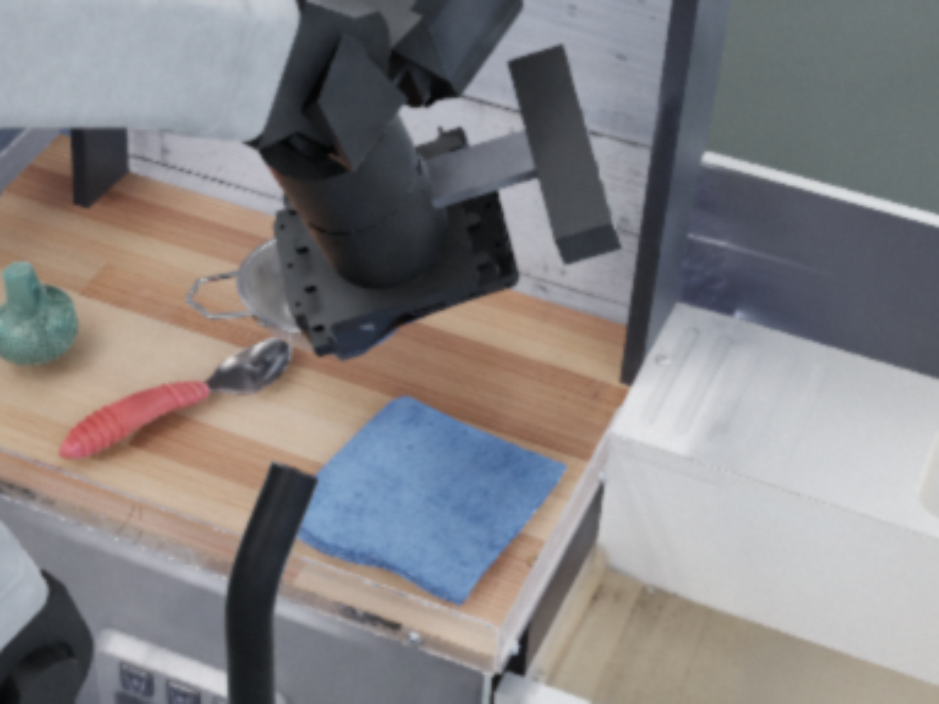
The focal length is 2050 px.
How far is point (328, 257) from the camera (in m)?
0.883
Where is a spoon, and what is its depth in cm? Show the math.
Pixel: (257, 375)
Endpoints: (58, 448), (290, 353)
Span in pixels = sqrt((290 - 58)^2 + (448 - 353)^2) = 251 px
Real span: about 13.5 cm
Depth = focal length * real span / span in pixels = 2050 * 13.5 / 251 = 110.3 cm
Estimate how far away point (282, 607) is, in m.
1.030
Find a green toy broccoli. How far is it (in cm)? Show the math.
Pixel: (37, 316)
Endpoints: (0, 306), (77, 329)
Span in pixels = sqrt((77 - 0)^2 + (329 - 306)^2) = 80 px
Real span: about 4.2 cm
Depth = focal length * real span / span in pixels = 2050 * 4.2 / 80 = 107.6 cm
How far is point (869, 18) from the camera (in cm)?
157.2
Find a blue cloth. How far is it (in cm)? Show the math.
Pixel: (409, 485)
Endpoints: (330, 459), (512, 539)
Span in pixels = sqrt((512 - 330)^2 + (539 - 459)^2) = 199 px
Real span: about 10.3 cm
Depth = focal length * real span / span in pixels = 2050 * 10.3 / 199 = 106.1 cm
